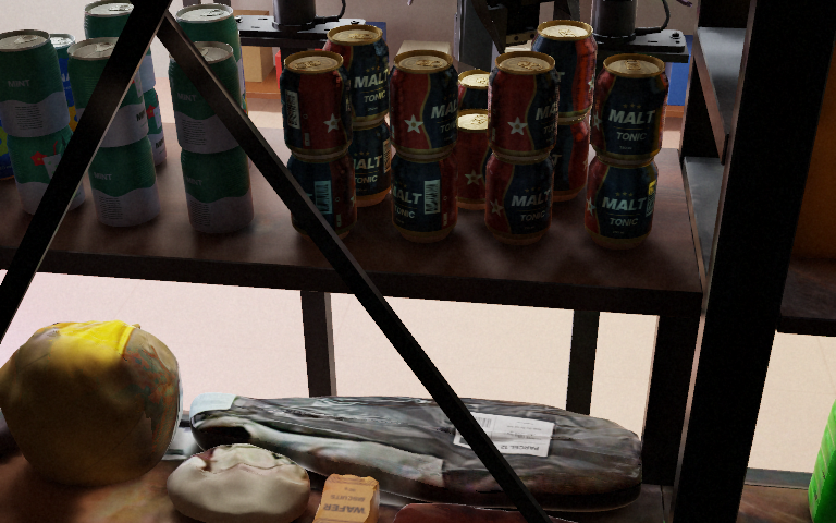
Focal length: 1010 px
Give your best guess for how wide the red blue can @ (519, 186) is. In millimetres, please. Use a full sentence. Width-wise, the red blue can @ (519, 186) comes in at 64 mm.
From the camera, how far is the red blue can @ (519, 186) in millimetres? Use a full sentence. By my estimate, the red blue can @ (519, 186) is 943 mm from the camera.
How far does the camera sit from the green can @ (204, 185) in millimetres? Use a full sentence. The distance from the camera to the green can @ (204, 185) is 980 mm.
